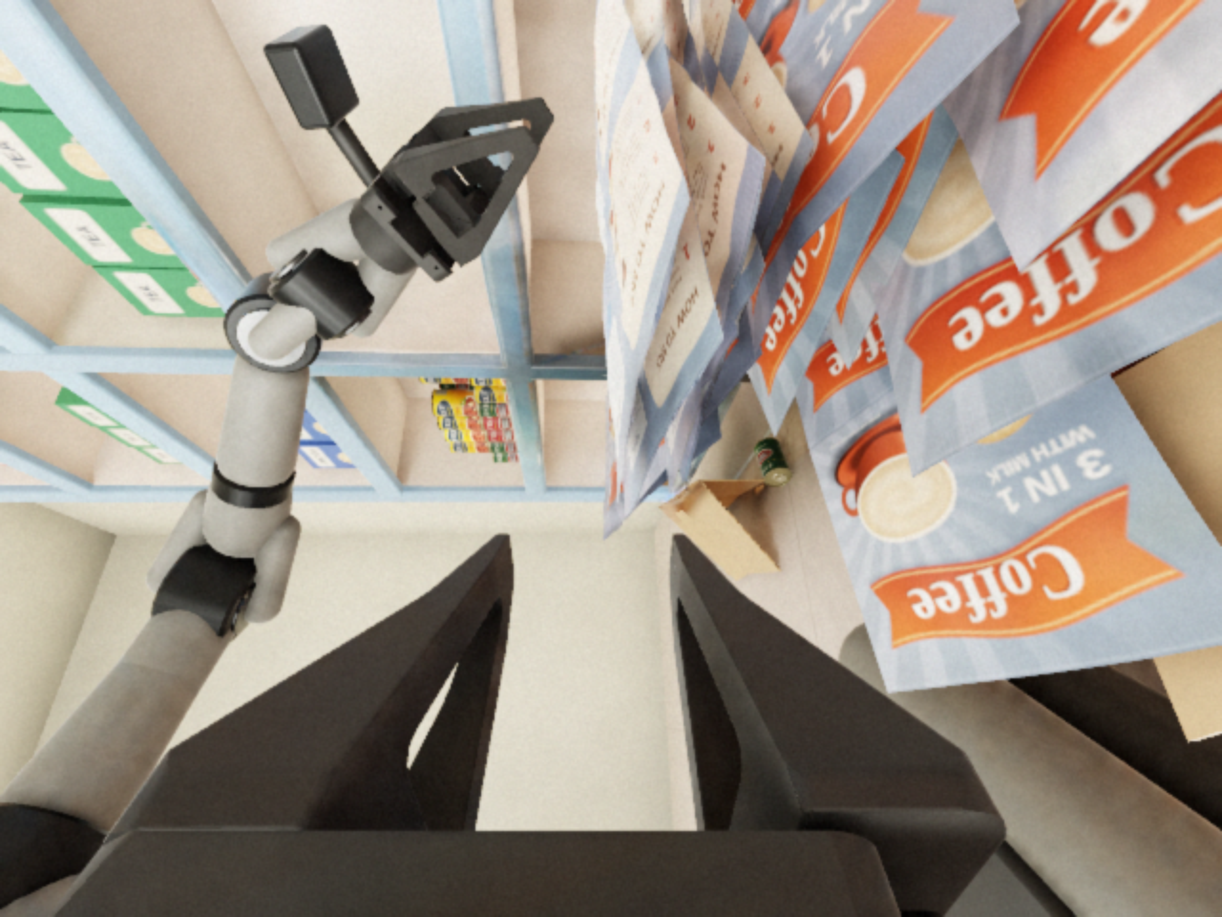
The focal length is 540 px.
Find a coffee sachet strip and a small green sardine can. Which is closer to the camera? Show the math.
Coffee sachet strip: at (629, 190), depth: about 16.1 cm
Small green sardine can: at (770, 447), depth: about 105.0 cm
Compare the depths: 16.1 < 105.0
Closer to the camera: coffee sachet strip
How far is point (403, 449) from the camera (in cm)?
137.4
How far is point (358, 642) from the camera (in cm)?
7.5
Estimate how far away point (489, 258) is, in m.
0.65
